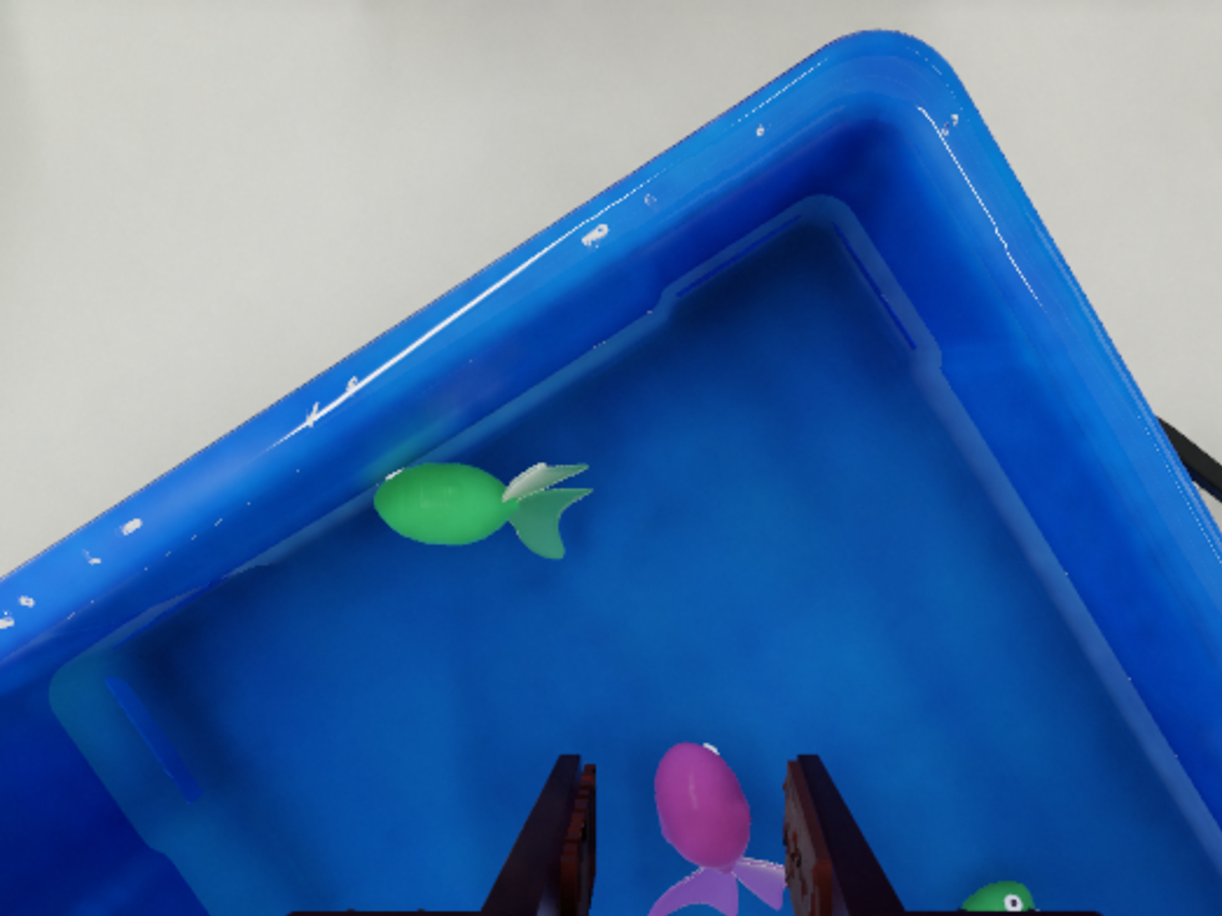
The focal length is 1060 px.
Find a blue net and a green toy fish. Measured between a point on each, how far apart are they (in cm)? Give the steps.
Blue net: at (1213, 475), depth: about 19.0 cm
Green toy fish: at (424, 508), depth: about 19.0 cm
Offset across the image: about 14.2 cm
Depth offset = 19.0 - 19.0 = 0.0 cm
Total distance = sqrt(offset across the image^2 + depth offset^2) = sqrt(14.2^2 + 0.0^2) = 14.2 cm
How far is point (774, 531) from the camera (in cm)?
22.6
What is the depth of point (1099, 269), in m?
0.23
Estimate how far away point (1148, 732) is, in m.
0.21
